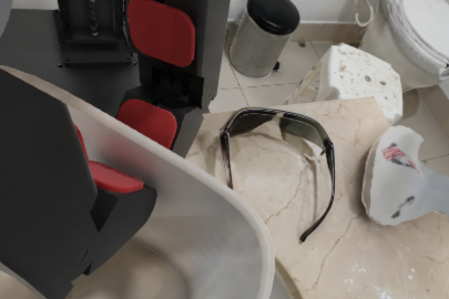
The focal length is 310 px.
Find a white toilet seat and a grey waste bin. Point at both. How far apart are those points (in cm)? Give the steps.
White toilet seat: at (432, 57), depth ≈ 131.8 cm
Grey waste bin: at (248, 48), depth ≈ 141.0 cm
Offset in the image plane ≈ 79.0 cm
Depth offset = 141.0 − 131.8 = 9.2 cm
Distance = √(offset in the image plane² + depth offset²) = √(79.0² + 9.2²) = 79.5 cm
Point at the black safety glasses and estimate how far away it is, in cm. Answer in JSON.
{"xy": [315, 142], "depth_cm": 37.7}
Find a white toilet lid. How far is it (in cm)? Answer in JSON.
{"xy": [431, 9], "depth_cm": 141.8}
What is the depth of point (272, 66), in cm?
152.5
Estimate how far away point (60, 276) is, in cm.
10.6
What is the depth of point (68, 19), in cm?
70.1
